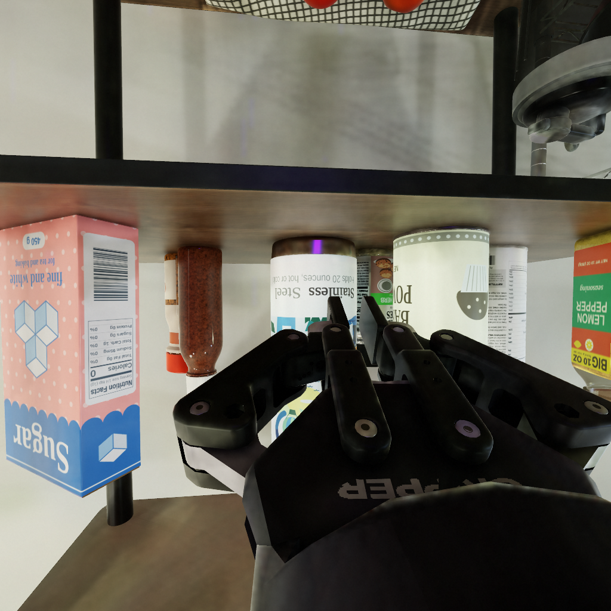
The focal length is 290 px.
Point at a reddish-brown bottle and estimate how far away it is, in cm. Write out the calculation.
Location: (193, 285)
Edge pixels: (199, 245), (201, 376)
Size in the image = sqrt((201 - 199)^2 + (376 - 245)^2) = 131 px
Physical size: about 12.3 cm
Distance from the camera = focal length * physical size / size in the image = 290 * 12.3 / 131 = 27.2 cm
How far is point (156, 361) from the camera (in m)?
0.518
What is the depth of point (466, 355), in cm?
11.2
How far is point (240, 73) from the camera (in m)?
0.505
